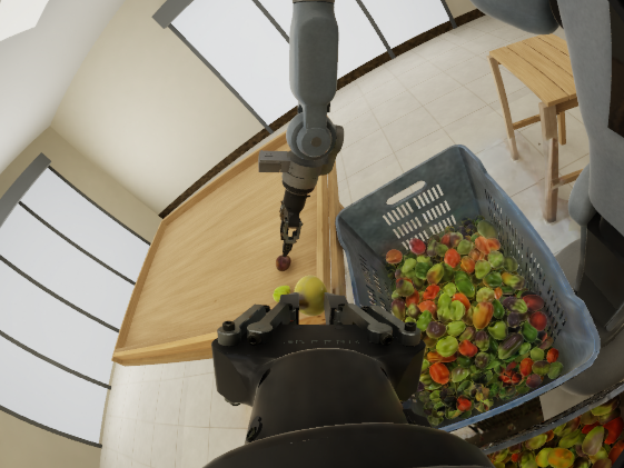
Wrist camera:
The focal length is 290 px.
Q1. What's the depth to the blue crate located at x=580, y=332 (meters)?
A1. Around 0.309 m

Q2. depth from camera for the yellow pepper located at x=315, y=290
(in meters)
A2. Around 0.215 m

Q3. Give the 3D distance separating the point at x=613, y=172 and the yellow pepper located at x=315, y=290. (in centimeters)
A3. Around 39.1 cm

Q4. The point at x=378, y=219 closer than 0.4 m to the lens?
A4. Nope

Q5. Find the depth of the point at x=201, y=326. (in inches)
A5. Around 33.7 in

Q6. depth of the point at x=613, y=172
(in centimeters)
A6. Around 21.6 cm

